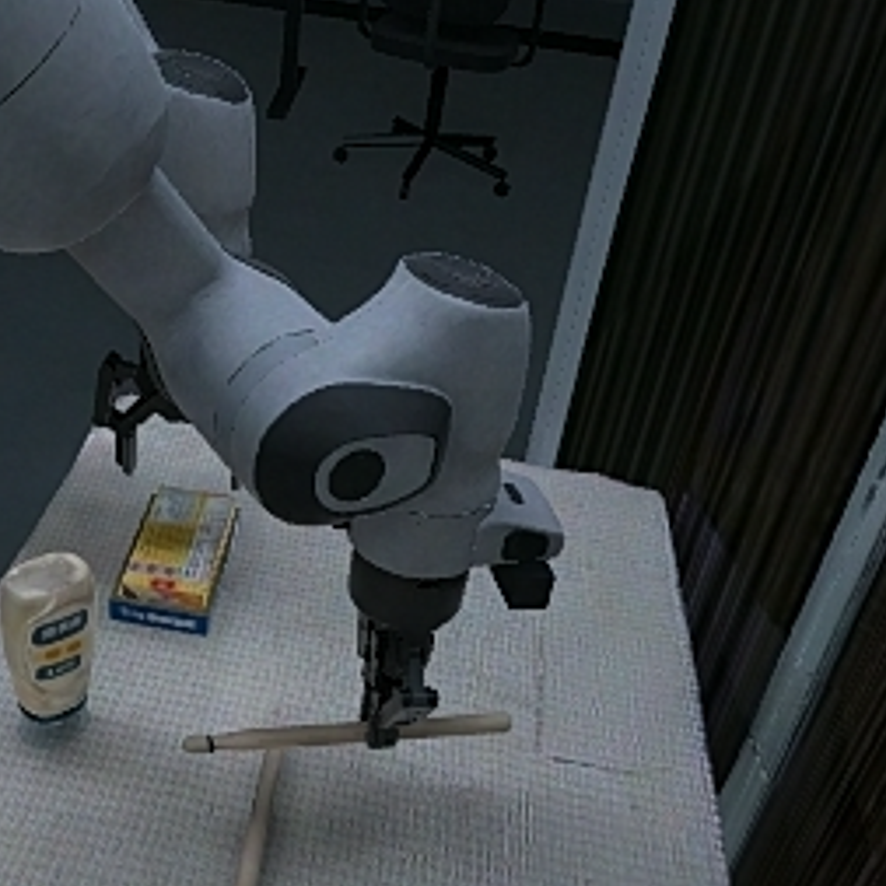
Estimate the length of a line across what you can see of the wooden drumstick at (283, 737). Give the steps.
Real size ≈ 12.5 cm
Endpoints: (182, 744), (363, 732)
Size in the image = √((363 − 182)² + (744 − 732)²) = 181 px
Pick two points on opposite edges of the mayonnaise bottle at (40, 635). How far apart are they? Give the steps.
Real size ≈ 6.4 cm
Endpoints: (4, 635), (94, 635)
Size in the image = 94 − 4 = 90 px
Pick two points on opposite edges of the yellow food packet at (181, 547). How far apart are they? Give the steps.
Real size ≈ 7.7 cm
Endpoints: (140, 533), (220, 560)
Size in the image = √((220 − 140)² + (560 − 533)²) = 84 px
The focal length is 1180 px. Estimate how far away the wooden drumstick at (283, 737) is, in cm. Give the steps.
Depth = focal length × real size / size in the image = 1180 × 12.5 / 181 = 81.5 cm
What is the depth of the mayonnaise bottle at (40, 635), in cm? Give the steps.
Depth = focal length × real size / size in the image = 1180 × 6.4 / 90 = 83.9 cm
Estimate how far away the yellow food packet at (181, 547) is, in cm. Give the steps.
Depth = focal length × real size / size in the image = 1180 × 7.7 / 84 = 108.2 cm
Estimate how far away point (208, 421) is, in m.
0.629
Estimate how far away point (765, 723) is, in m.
1.228
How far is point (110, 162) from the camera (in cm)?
44.0
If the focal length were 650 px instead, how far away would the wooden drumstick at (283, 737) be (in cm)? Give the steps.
Depth = focal length × real size / size in the image = 650 × 12.5 / 181 = 44.9 cm
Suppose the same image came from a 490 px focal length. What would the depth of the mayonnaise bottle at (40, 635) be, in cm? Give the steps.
Depth = focal length × real size / size in the image = 490 × 6.4 / 90 = 34.8 cm
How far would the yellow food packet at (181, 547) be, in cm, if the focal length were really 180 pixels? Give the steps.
Depth = focal length × real size / size in the image = 180 × 7.7 / 84 = 16.5 cm
